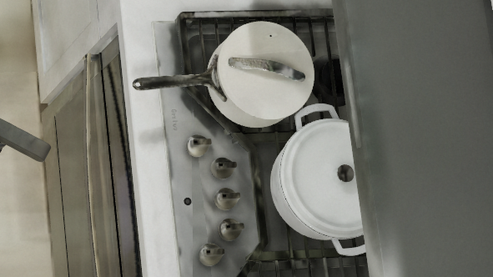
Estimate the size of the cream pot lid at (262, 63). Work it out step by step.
True size: about 20.3 cm
Endpoints: (243, 25), (288, 115)
Size in pixels = sqrt((288 - 243)^2 + (115 - 25)^2) = 101 px
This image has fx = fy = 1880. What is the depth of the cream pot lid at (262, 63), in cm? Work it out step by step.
Distance from the camera = focal length * true size / size in pixels = 1880 * 20.3 / 101 = 377.9 cm
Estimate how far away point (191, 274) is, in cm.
376.8
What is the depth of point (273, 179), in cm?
378.0
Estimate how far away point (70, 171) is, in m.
4.360
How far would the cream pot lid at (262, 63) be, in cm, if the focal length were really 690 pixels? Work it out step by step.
Distance from the camera = focal length * true size / size in pixels = 690 * 20.3 / 101 = 138.7 cm
